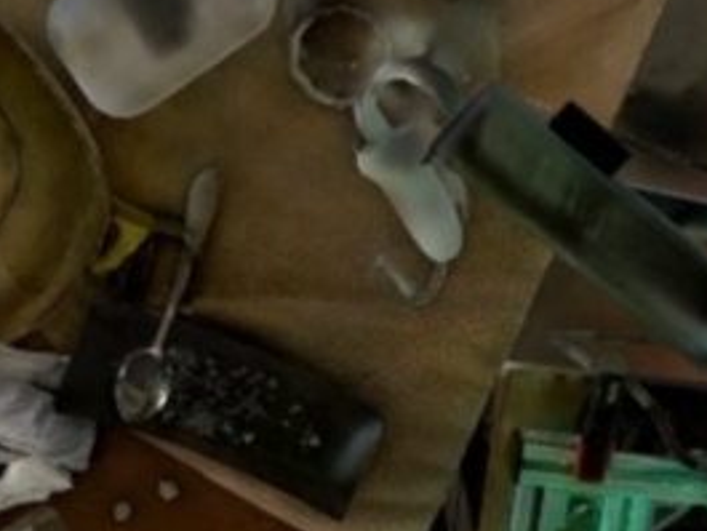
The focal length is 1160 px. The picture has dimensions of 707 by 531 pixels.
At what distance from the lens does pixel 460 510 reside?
4.736ft

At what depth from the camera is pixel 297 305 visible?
0.95 meters

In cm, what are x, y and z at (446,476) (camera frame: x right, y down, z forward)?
(7.8, 17.9, 97.9)

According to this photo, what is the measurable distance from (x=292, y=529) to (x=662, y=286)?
1.765 feet

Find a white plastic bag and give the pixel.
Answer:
(1,409)

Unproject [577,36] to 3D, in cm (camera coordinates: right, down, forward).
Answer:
(17.3, -17.7, 90.8)

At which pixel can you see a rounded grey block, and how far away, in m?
(198, 4), 0.814 m

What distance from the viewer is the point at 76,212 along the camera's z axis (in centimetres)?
91.0

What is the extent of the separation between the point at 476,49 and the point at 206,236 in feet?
0.85

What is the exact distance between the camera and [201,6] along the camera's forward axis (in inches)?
32.07

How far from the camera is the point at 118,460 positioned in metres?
0.98

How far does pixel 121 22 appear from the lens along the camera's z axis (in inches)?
32.19

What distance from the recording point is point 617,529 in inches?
38.91

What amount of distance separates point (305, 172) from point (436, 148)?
0.40 m

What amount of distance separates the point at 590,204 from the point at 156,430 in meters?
0.53

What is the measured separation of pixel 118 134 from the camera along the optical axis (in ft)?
3.03
